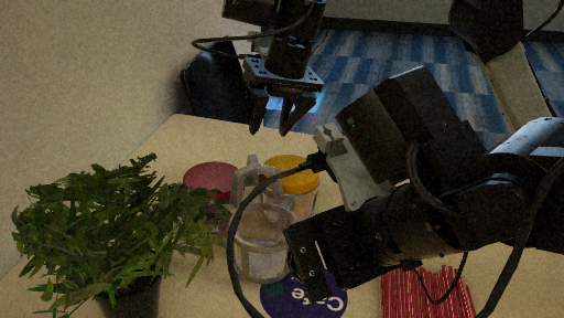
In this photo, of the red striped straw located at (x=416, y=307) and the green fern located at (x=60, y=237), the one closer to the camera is the green fern.
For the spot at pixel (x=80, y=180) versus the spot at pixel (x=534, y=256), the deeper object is the spot at pixel (x=534, y=256).
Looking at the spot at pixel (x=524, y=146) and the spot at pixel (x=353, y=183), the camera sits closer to the spot at pixel (x=524, y=146).
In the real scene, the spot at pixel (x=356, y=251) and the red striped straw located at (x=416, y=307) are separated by 26.5 centimetres, point to point.
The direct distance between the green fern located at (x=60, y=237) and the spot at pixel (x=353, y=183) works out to 28.7 centimetres.
